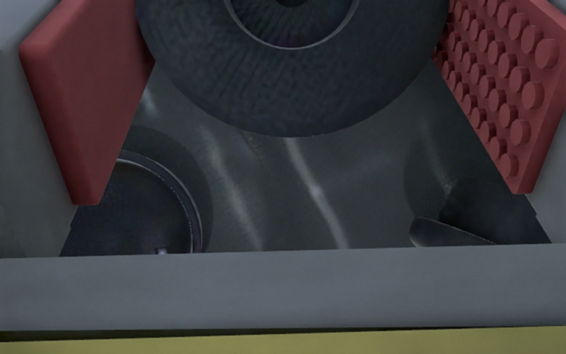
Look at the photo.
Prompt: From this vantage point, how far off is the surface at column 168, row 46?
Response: Close to 3.3 in.

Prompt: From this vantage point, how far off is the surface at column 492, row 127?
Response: Close to 2.7 in.

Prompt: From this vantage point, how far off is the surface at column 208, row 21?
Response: Close to 3.2 in.

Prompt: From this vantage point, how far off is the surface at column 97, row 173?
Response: Close to 2.5 in.

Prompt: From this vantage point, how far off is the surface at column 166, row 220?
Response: Close to 6.8 in.

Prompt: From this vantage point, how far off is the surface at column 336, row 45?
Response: Close to 3.3 in.

